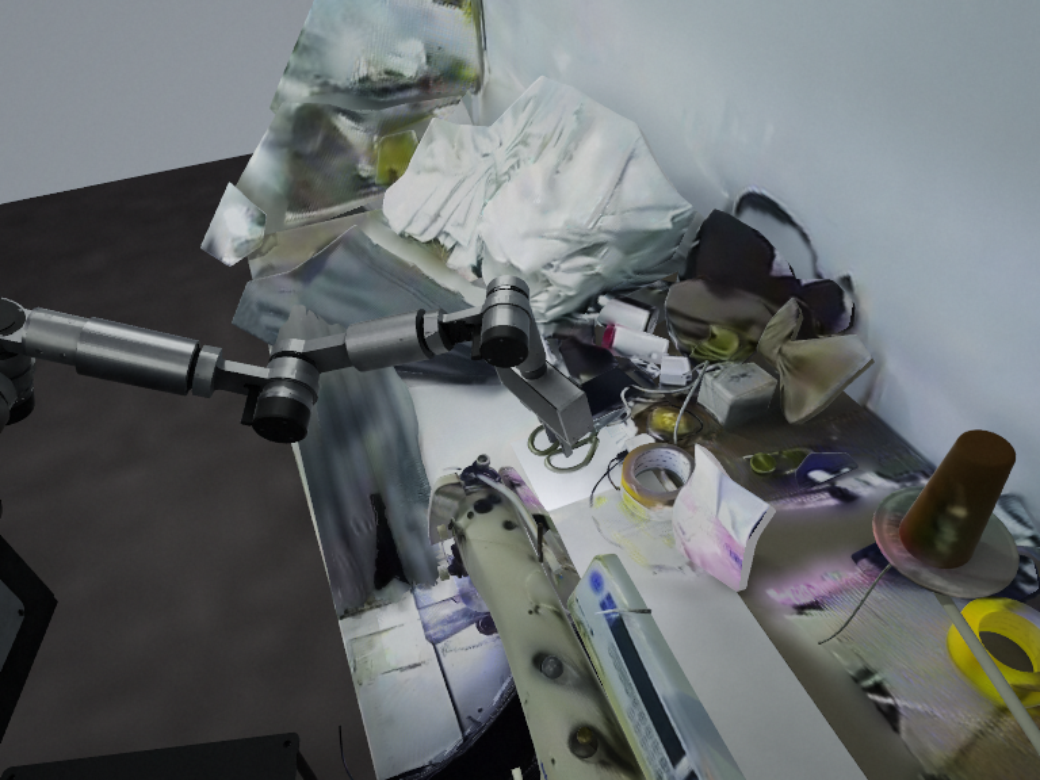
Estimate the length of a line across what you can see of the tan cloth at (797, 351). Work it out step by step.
Actual size ≈ 15.6 cm
Edge pixels: (769, 321), (838, 395)
Apparent size = √((838 - 769)² + (395 - 321)²) = 101 px
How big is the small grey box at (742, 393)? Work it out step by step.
Actual size ≈ 12.7 cm
Edge pixels: (697, 405), (775, 385)
Apparent size = √((775 - 697)² + (405 - 385)²) = 81 px
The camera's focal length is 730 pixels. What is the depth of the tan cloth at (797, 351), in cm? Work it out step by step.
Depth = focal length × actual size / apparent size = 730 × 15.6 / 101 = 112.8 cm
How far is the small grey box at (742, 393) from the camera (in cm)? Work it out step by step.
Depth = focal length × actual size / apparent size = 730 × 12.7 / 81 = 114.5 cm
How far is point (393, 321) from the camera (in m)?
0.841
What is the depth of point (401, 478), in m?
1.125
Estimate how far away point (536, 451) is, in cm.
108.0
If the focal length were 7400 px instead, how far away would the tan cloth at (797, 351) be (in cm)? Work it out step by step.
Depth = focal length × actual size / apparent size = 7400 × 15.6 / 101 = 1143.0 cm
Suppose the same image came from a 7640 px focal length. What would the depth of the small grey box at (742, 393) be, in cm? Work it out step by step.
Depth = focal length × actual size / apparent size = 7640 × 12.7 / 81 = 1197.9 cm
